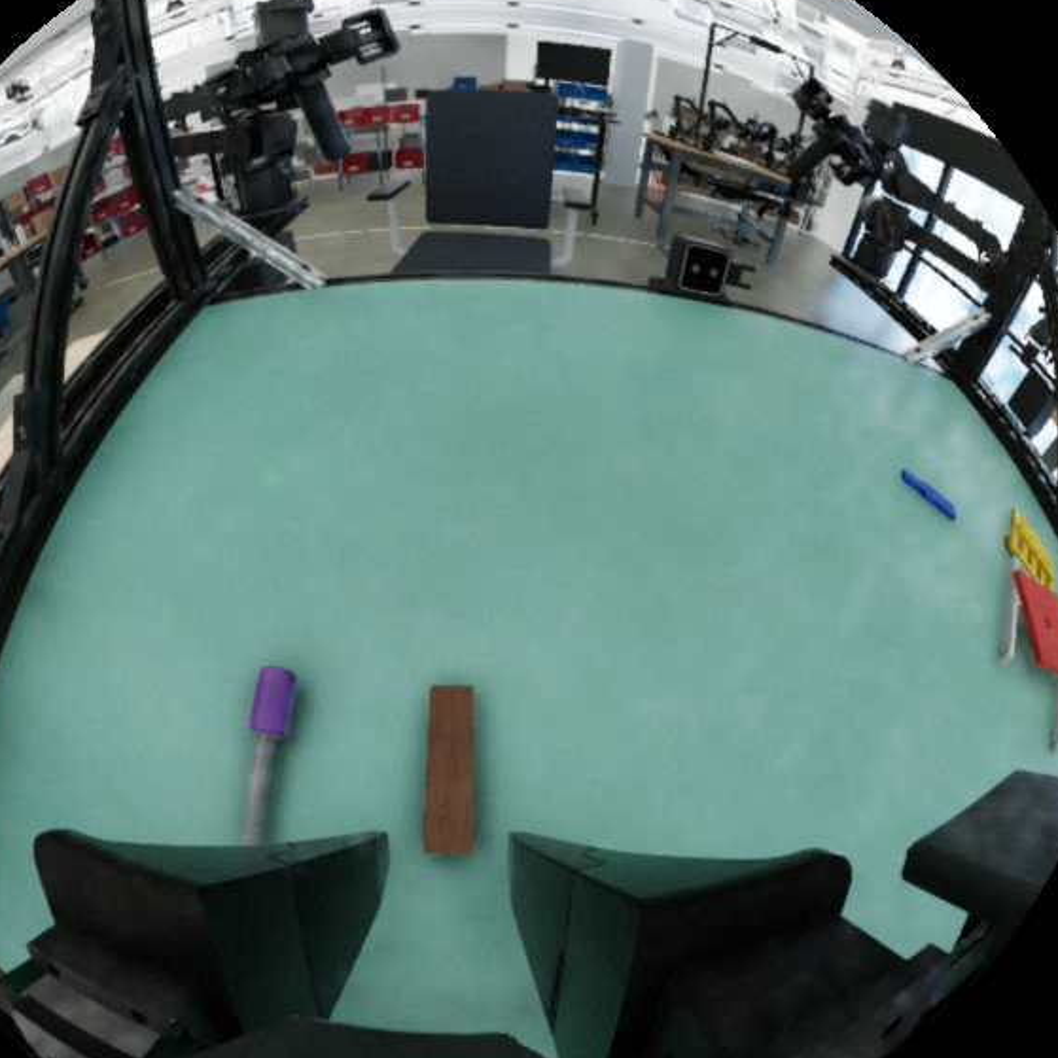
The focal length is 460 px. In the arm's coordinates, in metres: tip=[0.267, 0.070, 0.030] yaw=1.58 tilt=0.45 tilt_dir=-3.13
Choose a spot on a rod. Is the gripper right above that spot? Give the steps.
Rod: pixel (271, 686)
Spot straight below the gripper: (448, 842)
Gap right in the image ~ -0.057 m
Gap up in the image ~ 0.045 m
Image right, in the arm's axes = (cos(yaw), sin(yaw)) = (cos(1.58), sin(1.58)) = (-0.009, 1.000)
Image up, in the arm's axes = (-sin(yaw), cos(yaw)) = (-1.000, -0.009)
Move = gap right * image right + gap up * image up = -0.057 * (-0.009, 1.000) + 0.045 * (-1.000, -0.009) = (-0.044, -0.057) m
Target = tip + move = (0.267, 0.070) + (-0.044, -0.057) = (0.223, 0.013) m
Length of the move = sqrt((-0.044)**2 + (-0.057)**2) = 0.072 m
Lined up (within 0.02 m)? 0.072 >= 0.02, so no
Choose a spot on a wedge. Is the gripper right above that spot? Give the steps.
Wedge: pixel (457, 739)
Spot straight below the gripper: (448, 842)
Gap right in the image ~ 0.002 m
Gap up in the image ~ 0.032 m
Image right, in the arm's axes = (cos(yaw), sin(yaw)) = (cos(1.58), sin(1.58)) = (-0.009, 1.000)
Image up, in the arm's axes = (-sin(yaw), cos(yaw)) = (-1.000, -0.009)
Move = gap right * image right + gap up * image up = 0.002 * (-0.009, 1.000) + 0.032 * (-1.000, -0.009) = (-0.032, 0.002) m
Target = tip + move = (0.267, 0.070) + (-0.032, 0.002) = (0.235, 0.072) m
Length of the move = sqrt((-0.032)**2 + 0.002**2) = 0.032 m
Lined up (within 0.02 m)? 0.032 >= 0.02, so no
